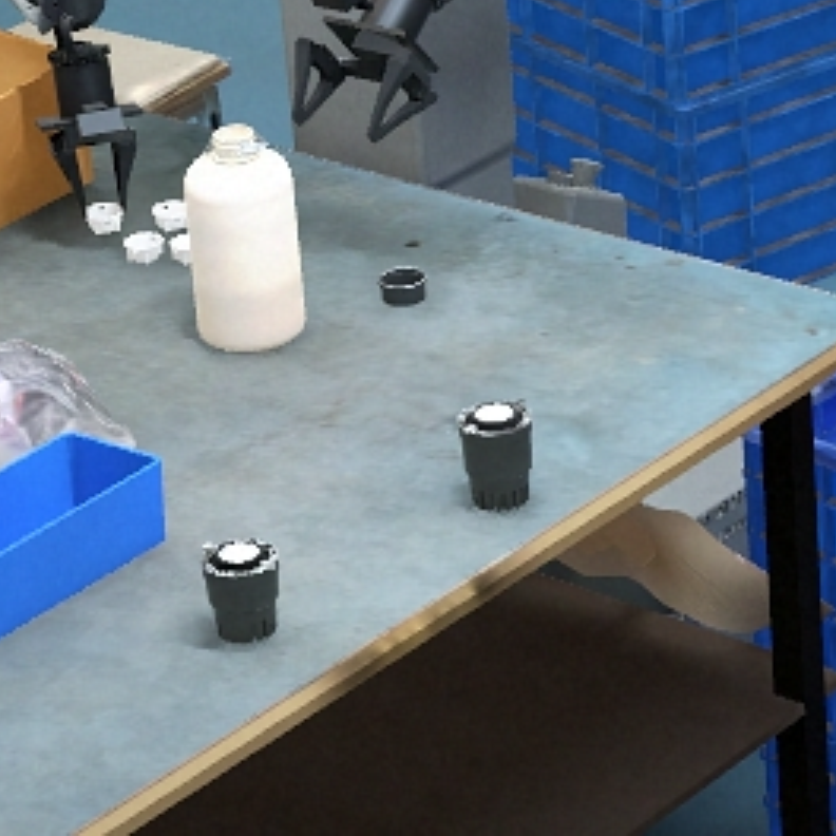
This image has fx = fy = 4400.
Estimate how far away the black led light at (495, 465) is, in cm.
378.3
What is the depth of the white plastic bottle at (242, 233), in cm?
414.9
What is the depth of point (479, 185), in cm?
460.4
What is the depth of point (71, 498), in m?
3.86
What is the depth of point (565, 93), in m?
6.09
